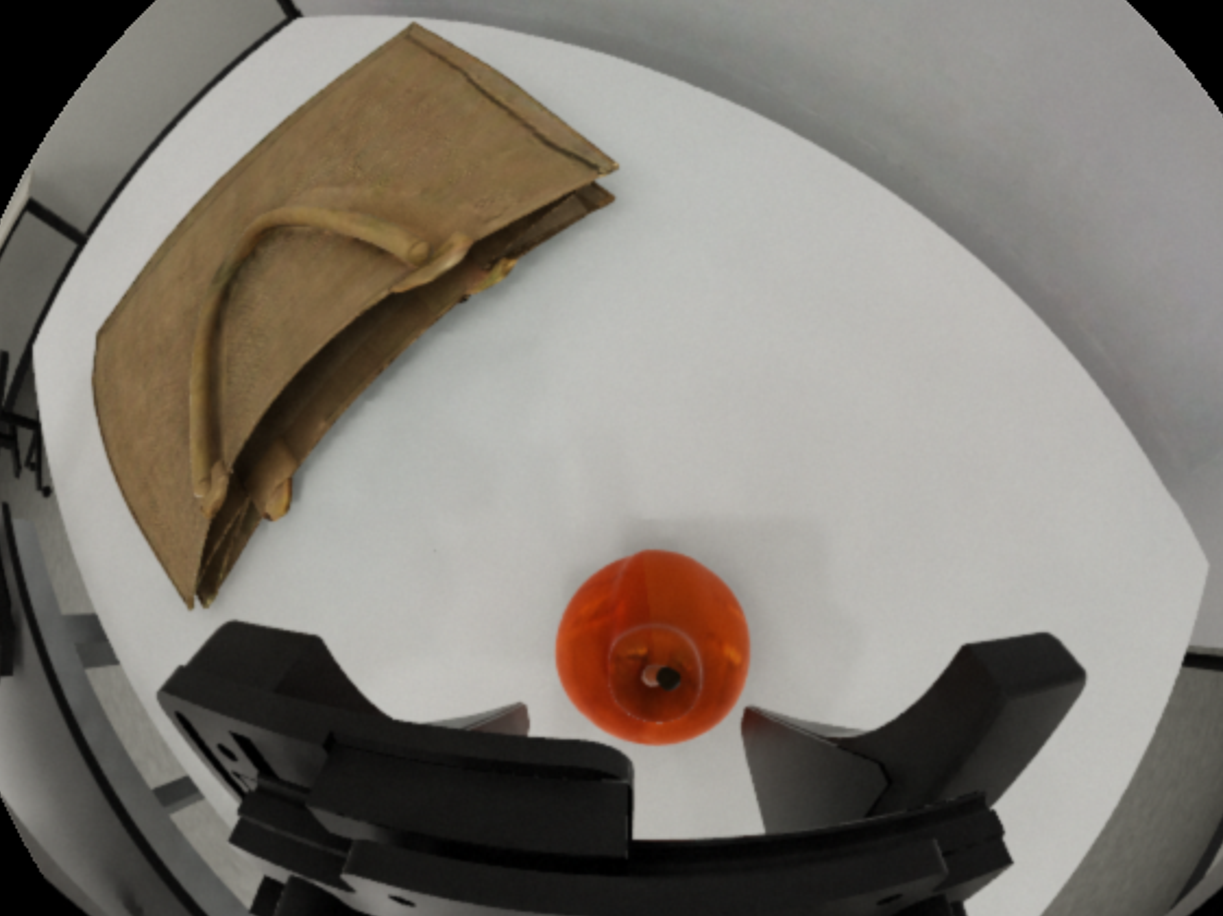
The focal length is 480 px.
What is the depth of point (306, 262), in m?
0.205
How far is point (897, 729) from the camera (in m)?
0.064
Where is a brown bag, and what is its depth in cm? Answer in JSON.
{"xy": [295, 275], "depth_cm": 20.4}
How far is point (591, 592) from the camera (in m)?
0.184
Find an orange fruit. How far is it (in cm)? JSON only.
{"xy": [685, 648], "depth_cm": 14.8}
